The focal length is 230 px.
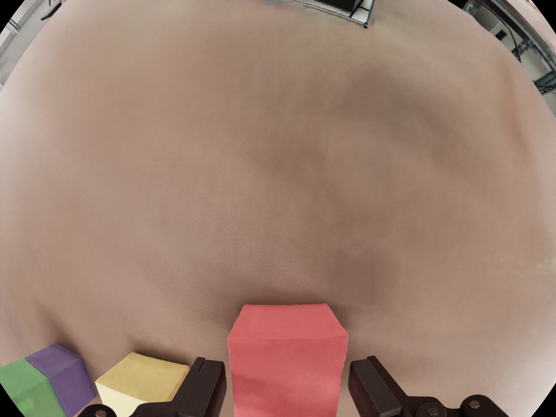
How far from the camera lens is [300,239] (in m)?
0.158

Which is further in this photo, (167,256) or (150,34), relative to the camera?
(150,34)

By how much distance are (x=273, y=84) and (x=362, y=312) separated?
0.644 ft

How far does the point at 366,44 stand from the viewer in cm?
17.5

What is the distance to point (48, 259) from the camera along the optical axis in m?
0.155

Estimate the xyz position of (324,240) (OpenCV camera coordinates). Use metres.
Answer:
(0.033, 0.023, 0.157)

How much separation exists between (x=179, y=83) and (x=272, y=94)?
0.088 meters

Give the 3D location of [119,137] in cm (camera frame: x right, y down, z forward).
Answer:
(-14.7, -6.5, 16.6)

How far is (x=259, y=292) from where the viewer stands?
0.154 metres

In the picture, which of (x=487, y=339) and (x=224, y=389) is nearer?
(x=224, y=389)

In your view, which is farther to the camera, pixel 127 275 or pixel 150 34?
pixel 150 34

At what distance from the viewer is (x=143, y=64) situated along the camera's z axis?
0.571ft

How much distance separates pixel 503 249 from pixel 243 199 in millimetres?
273

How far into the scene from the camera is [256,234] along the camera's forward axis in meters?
0.158

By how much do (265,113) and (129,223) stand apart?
0.468 feet

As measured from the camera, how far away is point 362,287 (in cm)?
15.4

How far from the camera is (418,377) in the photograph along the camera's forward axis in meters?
0.144
